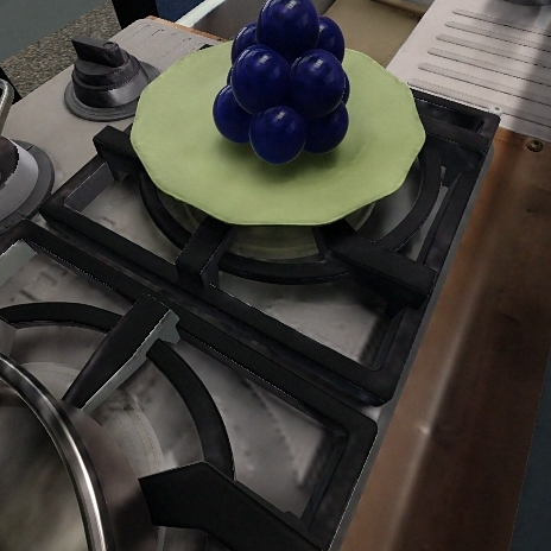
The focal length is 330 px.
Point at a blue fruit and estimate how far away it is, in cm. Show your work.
Position in the image: (271, 95)
Endpoints: (227, 82), (348, 82)
Apparent size = 348 − 227 = 121 px
Actual size ≈ 3.5 cm
Distance from the camera = focal length × actual size / apparent size = 330 × 3.5 / 121 = 9.5 cm
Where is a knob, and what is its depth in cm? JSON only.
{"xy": [113, 74], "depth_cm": 15.3}
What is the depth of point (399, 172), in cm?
10.2
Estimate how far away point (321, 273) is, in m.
0.102
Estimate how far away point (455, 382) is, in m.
0.112
